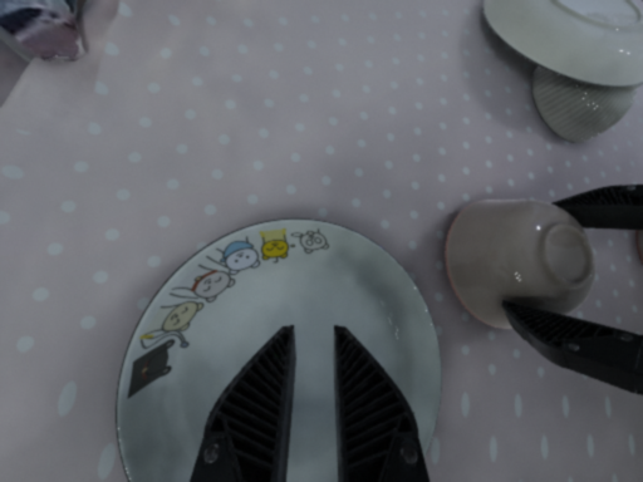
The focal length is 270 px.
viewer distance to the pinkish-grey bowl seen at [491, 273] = 214 mm
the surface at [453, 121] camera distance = 300 mm
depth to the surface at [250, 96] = 238 mm
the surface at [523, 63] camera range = 348 mm
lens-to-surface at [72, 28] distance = 187 mm
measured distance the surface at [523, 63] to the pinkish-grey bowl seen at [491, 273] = 315 mm
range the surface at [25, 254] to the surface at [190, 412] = 153 mm
